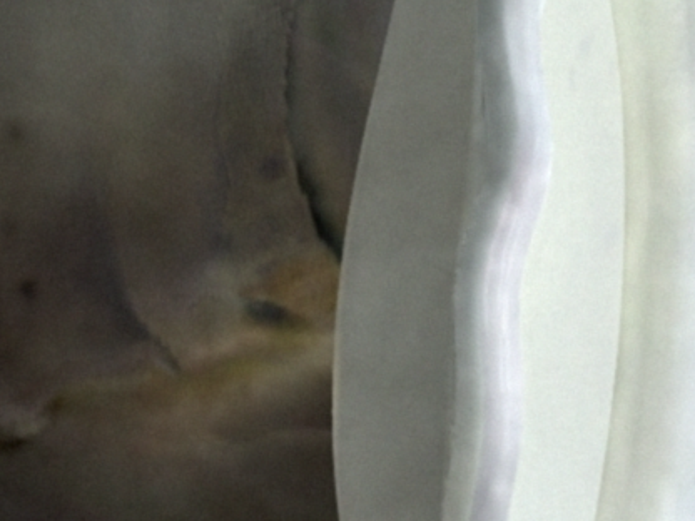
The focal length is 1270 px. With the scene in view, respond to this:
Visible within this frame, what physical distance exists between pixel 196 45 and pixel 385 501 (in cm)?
19.8

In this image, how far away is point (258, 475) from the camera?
11.36 inches

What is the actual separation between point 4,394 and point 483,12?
0.676 ft

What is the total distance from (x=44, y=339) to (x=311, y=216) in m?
0.083

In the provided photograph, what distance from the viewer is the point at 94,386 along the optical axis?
11.32 inches

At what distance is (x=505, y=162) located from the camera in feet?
0.277

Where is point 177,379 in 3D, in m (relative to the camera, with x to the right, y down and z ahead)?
(-0.040, 0.028, 0.303)

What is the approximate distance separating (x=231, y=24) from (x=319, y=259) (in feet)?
0.227

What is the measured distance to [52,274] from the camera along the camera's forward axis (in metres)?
0.281

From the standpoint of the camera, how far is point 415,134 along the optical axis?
11.4 centimetres

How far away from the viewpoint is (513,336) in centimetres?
8.1

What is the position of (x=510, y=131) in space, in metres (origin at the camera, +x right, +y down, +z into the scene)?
(0.011, -0.009, 0.084)

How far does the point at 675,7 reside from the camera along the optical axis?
0.803 feet

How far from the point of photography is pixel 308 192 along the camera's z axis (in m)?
0.332

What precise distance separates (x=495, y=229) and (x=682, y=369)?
19.6cm

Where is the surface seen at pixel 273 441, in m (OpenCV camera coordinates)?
(-0.017, 0.043, 0.300)

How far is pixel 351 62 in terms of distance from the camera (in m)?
0.331

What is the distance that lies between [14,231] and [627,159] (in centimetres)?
12.8
